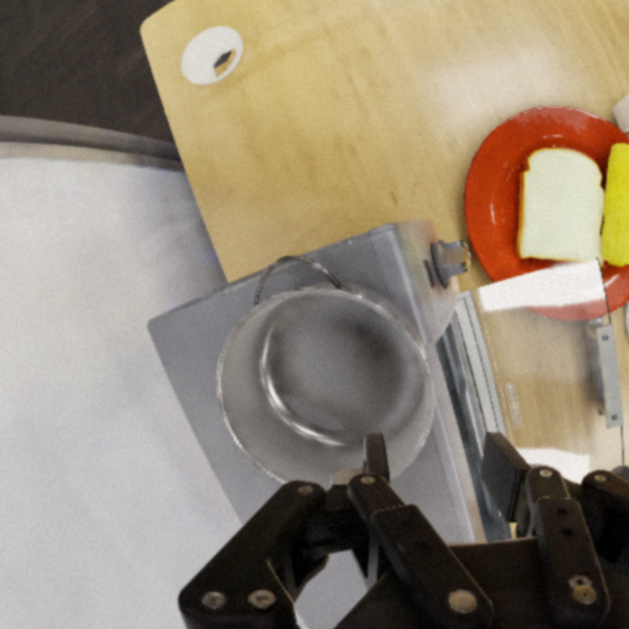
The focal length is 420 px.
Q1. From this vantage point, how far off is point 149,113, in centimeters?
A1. 142.0

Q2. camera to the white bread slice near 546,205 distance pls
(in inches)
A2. 16.0

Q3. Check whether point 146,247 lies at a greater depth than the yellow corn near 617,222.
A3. Yes.

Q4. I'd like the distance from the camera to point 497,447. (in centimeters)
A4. 13.8

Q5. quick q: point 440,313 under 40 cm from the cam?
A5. Yes.

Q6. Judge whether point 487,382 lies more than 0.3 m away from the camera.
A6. Yes.

